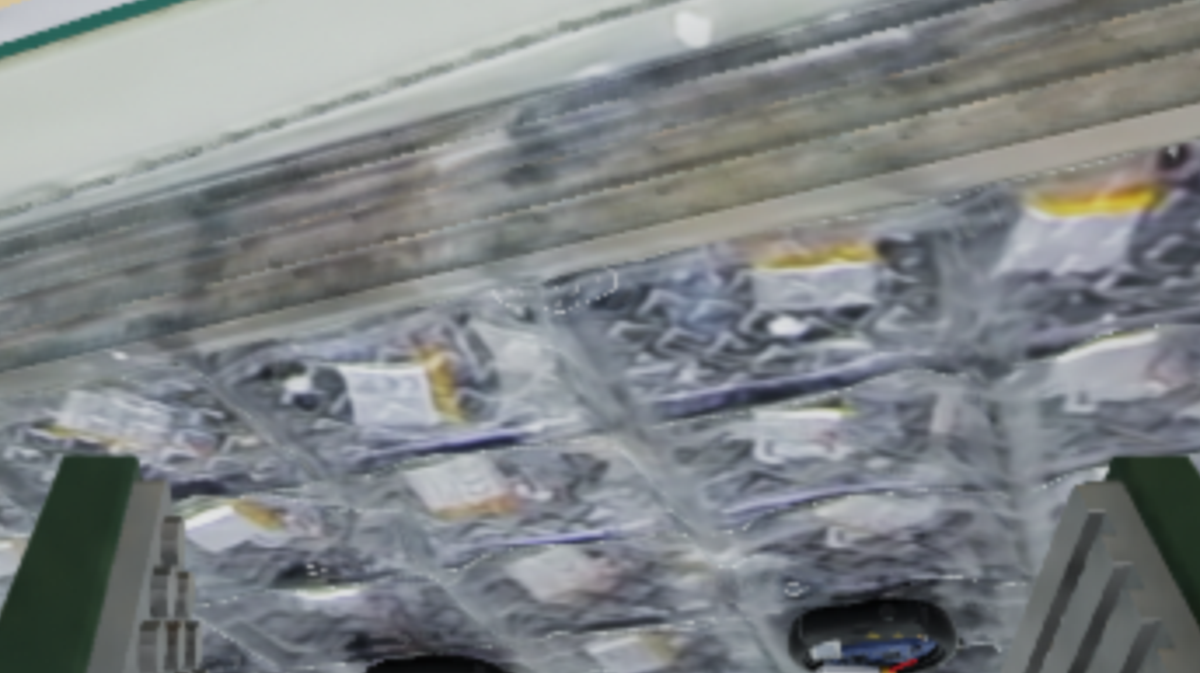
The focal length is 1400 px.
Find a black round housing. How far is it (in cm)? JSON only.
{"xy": [898, 622], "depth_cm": 36.2}
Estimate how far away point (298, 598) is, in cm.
38.7
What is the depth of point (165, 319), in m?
0.270
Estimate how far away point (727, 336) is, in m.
0.265
